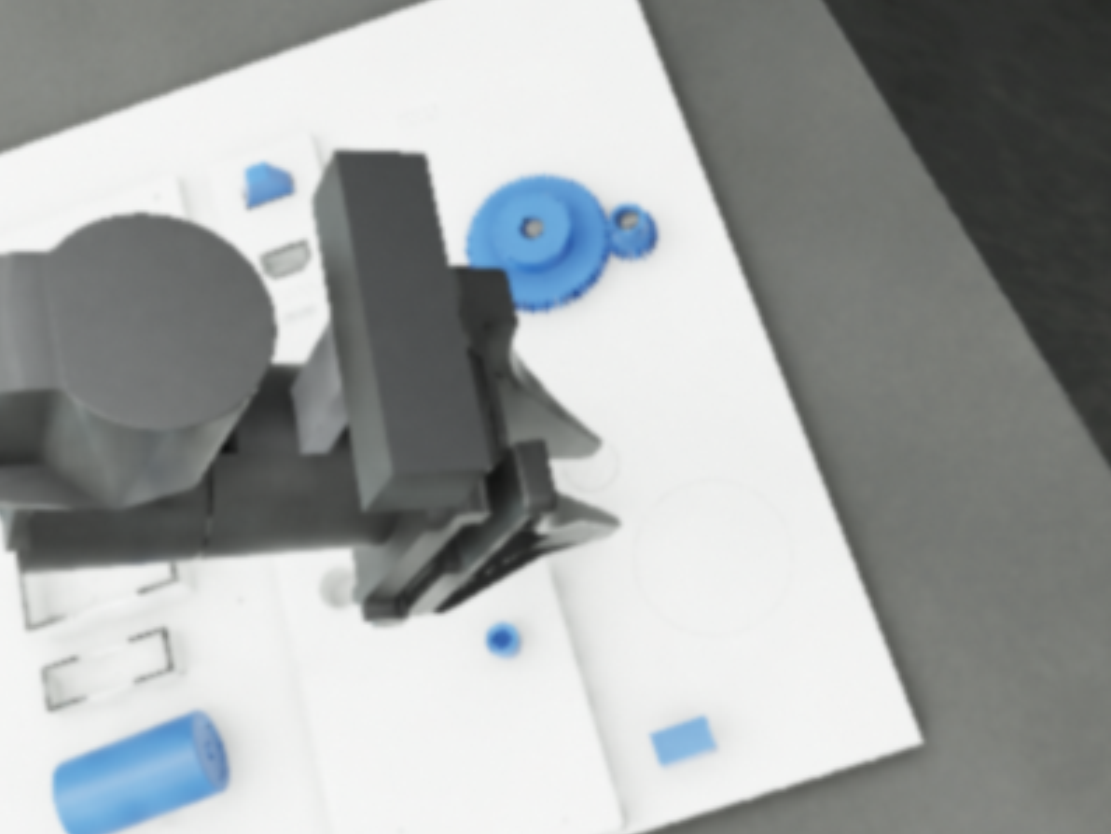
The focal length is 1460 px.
Query: Width of the large blue cylinder at pixel x=90, y=787 please.
Options: 0.9 inches | 1.3 inches
Result: 1.3 inches
Query: The large blue cylinder at pixel x=90, y=787 — how long is it?
Options: 2.6 inches | 4.7 inches
Result: 2.6 inches
Query: How long would a straight line from the large blue gear at pixel x=549, y=200 to the large blue cylinder at pixel x=90, y=787 be?
Options: 23.9 inches | 11.5 inches
Result: 11.5 inches
